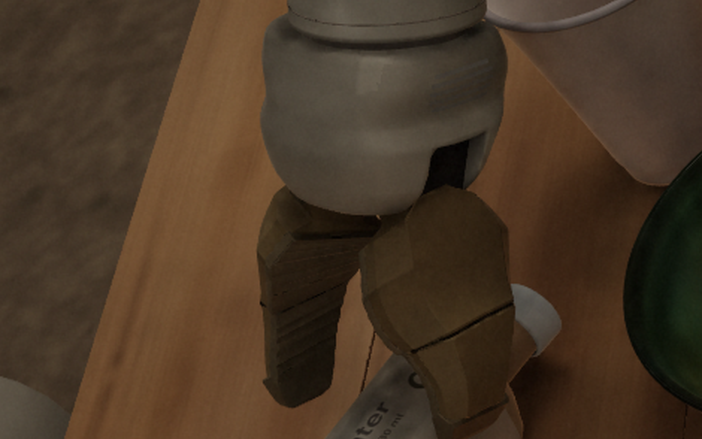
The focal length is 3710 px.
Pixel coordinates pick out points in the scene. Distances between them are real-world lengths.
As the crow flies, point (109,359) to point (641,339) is 1 foot.
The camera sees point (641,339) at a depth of 5 feet.
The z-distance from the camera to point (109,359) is 6 feet.
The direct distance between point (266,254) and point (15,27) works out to 4 feet.
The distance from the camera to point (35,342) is 8 feet.
